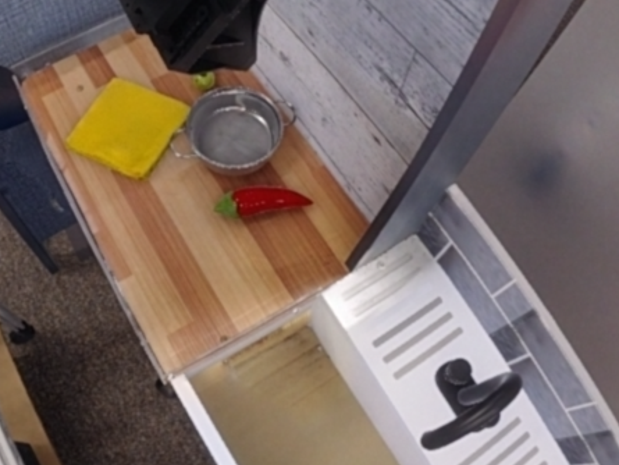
Less than 36 cm between the lens and the silver metal pot seen at (x=219, y=120)?
No
Depth comparison between the point at (x=520, y=443) and the yellow cloth seen at (x=123, y=119): which is farther?
The yellow cloth seen at (x=123, y=119)
Tell me if the point at (x=443, y=139) is farther away than the red pepper seen at (x=248, y=203).
No
How far would I have to move to get from the red pepper seen at (x=248, y=203) to the point at (x=105, y=358) in a straight line? (in centimetres)
About 61 cm
